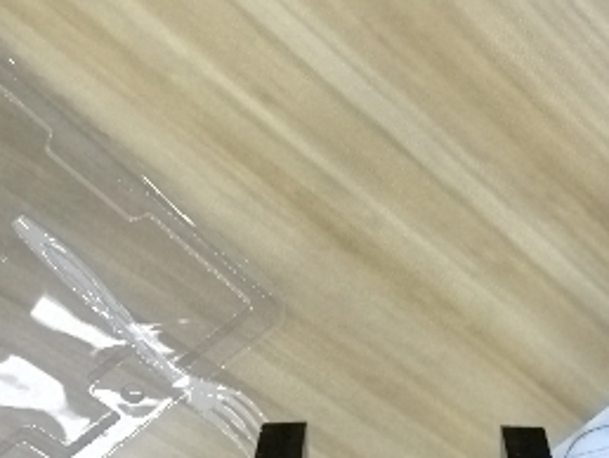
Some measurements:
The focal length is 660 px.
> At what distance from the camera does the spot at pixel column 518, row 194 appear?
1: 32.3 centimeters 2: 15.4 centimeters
1: 32.3 centimeters
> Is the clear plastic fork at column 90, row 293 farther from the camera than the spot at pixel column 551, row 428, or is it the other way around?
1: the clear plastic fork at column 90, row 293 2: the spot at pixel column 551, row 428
2: the spot at pixel column 551, row 428
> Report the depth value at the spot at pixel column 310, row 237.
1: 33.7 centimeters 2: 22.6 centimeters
1: 33.7 centimeters
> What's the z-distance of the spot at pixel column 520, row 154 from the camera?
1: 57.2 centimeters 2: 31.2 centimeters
2: 31.2 centimeters
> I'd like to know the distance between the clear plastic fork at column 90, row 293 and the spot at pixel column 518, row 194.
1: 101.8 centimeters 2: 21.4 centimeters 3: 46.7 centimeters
2: 21.4 centimeters
